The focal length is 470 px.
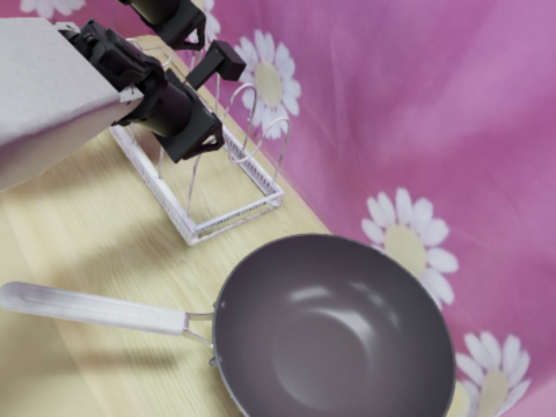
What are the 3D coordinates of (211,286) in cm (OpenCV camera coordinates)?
(-10.1, 11.8, 71.9)

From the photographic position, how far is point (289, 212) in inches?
33.52

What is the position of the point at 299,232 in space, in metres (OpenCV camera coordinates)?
(0.038, 0.041, 0.825)

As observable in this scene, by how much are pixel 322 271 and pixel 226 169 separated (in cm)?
29.0

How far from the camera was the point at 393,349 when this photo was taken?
0.681 meters

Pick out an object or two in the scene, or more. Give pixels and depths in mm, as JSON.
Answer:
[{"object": "dark wok", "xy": [273, 307], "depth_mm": 697}, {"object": "wire rack", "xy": [238, 154], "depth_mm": 911}]

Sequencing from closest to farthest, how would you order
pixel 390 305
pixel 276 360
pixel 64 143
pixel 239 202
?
pixel 64 143, pixel 276 360, pixel 390 305, pixel 239 202

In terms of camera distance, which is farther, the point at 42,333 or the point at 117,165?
the point at 117,165

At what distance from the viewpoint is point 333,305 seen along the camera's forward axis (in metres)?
0.723

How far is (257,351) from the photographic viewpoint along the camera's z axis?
0.652 m

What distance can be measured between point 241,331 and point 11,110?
1.399 feet

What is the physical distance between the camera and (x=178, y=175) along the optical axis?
0.861 m

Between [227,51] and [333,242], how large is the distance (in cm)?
31.9

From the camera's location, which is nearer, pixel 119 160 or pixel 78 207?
pixel 78 207

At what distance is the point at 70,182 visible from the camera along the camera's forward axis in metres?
0.803

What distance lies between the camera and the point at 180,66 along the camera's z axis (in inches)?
42.96

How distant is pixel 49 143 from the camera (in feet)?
1.152

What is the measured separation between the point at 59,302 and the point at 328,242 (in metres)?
0.370
